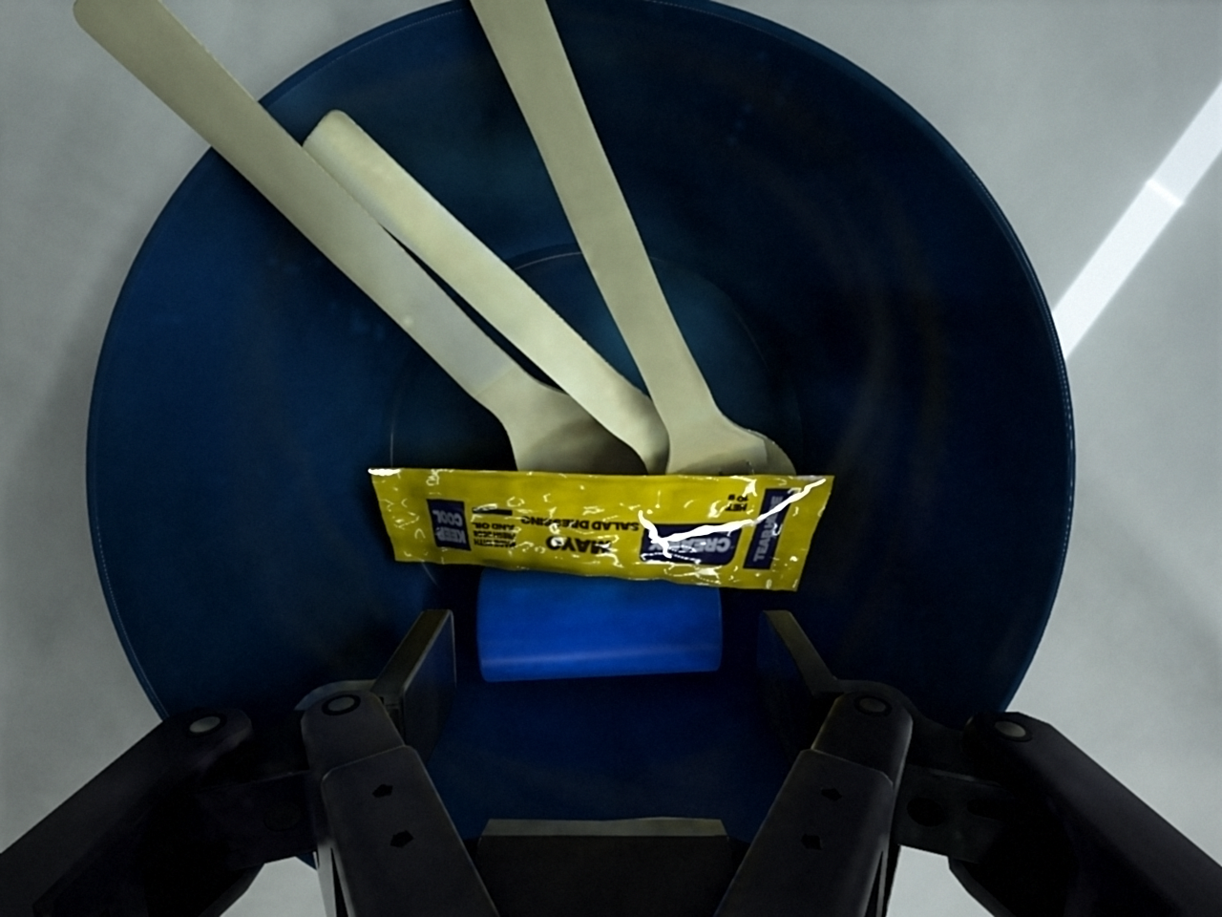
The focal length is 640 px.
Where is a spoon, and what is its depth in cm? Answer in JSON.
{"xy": [130, 38], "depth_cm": 8.7}
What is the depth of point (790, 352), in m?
0.17
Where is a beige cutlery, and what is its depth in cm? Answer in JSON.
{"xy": [663, 361], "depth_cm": 12.6}
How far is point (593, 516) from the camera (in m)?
0.15
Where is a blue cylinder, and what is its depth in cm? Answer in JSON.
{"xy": [563, 622], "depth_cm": 15.4}
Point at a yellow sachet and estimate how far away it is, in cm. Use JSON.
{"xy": [716, 524], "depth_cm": 15.2}
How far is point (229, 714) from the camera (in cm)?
9.9
